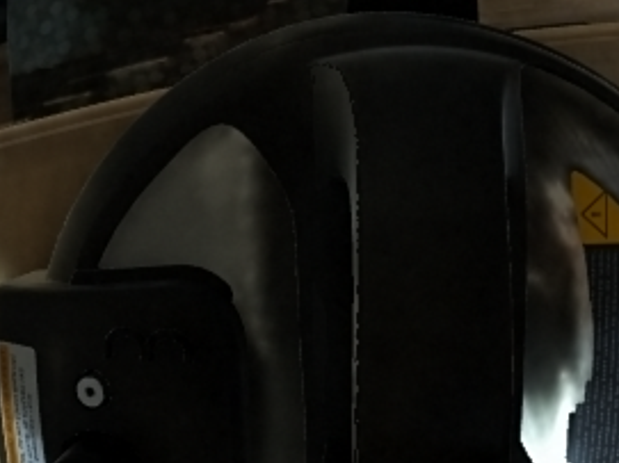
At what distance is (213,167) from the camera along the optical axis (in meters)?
0.18

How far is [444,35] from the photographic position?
17.3 centimetres

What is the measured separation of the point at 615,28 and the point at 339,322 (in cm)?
16.9

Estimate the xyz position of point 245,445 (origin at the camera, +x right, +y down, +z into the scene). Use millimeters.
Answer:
(-19, 61, 168)

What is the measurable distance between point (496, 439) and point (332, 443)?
0.04 m

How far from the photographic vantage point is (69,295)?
171 millimetres

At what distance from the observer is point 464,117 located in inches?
5.40

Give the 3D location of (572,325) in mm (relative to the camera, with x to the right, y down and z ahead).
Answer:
(75, 27, 163)

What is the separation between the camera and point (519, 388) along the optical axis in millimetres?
160

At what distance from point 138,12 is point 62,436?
45.0cm

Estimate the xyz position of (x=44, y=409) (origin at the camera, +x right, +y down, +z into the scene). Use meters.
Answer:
(-0.083, 0.054, 0.173)

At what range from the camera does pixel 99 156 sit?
0.23 meters

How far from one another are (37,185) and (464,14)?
17.8 cm

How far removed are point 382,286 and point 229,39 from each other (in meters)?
0.45

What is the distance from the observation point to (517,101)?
160 millimetres

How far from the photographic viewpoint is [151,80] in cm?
53.6

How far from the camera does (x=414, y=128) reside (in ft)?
0.45
